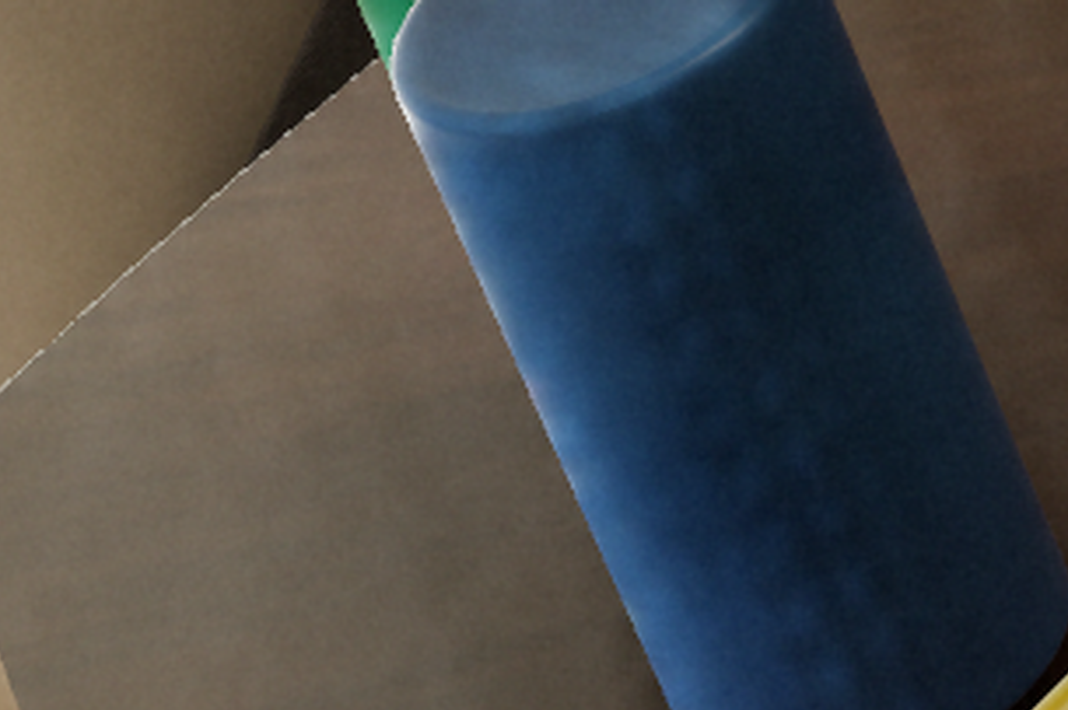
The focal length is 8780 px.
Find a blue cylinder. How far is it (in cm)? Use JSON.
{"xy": [838, 393], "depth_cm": 58.4}
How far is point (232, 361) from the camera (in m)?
0.68
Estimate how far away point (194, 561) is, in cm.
65.8
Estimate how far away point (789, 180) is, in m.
0.58
